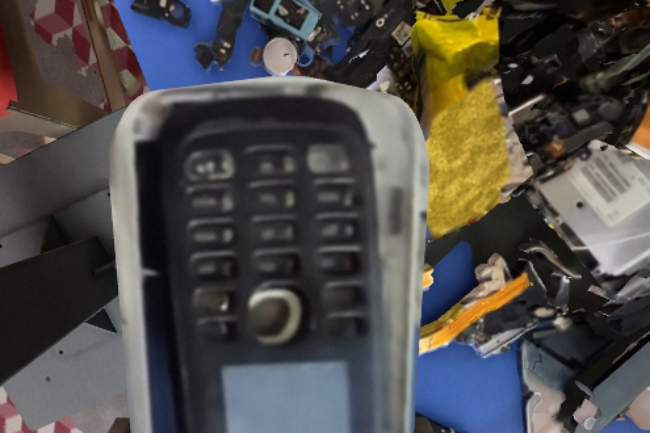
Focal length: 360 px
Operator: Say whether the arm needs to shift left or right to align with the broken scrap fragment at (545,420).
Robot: Confirmed: right.
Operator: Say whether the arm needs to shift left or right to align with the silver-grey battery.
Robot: Confirmed: right.
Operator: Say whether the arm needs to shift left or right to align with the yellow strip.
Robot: Confirmed: right.
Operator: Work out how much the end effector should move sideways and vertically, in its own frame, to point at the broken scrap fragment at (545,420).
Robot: Move 6.1 in right and 3.6 in down.
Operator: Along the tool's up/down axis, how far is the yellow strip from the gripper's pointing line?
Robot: 2.5 in up in the tool frame.
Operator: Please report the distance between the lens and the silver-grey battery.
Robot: It's 5.7 in away.
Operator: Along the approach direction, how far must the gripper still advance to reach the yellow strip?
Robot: 3.2 in forward.
